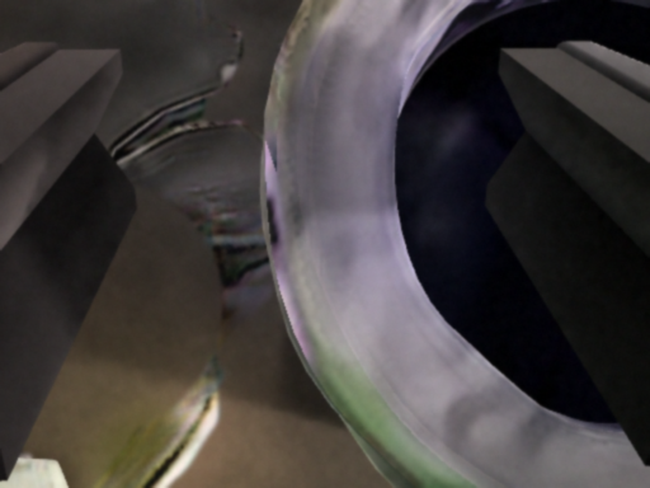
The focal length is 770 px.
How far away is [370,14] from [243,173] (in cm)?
15.1

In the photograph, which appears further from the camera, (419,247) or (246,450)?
(246,450)

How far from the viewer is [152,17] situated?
270mm

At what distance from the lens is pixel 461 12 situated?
4.88 inches

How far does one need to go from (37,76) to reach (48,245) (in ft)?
0.06

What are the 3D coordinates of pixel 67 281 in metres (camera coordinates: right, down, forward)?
(-0.025, 0.004, 0.076)

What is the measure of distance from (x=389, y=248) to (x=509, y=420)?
29 mm

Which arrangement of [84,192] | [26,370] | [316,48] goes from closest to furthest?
[26,370] → [84,192] → [316,48]

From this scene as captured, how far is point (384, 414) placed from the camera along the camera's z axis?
103 mm

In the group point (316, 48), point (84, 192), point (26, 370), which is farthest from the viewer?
point (316, 48)

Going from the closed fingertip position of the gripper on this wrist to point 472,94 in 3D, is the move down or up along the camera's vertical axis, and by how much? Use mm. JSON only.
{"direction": "up", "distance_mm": 20}

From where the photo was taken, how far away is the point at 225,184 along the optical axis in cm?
26.2

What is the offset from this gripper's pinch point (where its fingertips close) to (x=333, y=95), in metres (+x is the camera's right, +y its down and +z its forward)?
(0.003, -0.006, 0.009)

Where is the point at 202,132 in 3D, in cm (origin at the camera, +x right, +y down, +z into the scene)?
(-4.2, -3.8, 26.5)

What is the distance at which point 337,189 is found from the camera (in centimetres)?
11.0

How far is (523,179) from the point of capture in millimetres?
97

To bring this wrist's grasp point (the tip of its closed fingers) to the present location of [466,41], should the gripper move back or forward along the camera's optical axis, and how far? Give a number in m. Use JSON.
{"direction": "forward", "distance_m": 0.076}

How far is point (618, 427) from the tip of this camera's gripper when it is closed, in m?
0.07

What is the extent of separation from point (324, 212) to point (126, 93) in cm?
17.7

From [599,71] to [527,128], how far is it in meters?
0.02

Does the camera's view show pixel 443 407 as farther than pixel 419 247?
No

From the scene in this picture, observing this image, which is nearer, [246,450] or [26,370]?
[26,370]

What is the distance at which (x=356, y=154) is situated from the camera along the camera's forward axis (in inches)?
4.38

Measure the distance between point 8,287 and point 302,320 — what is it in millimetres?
45

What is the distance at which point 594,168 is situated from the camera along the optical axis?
0.07m

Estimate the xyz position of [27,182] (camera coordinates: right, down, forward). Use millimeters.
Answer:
(-24, -5, 63)

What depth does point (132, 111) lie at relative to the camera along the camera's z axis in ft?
0.87
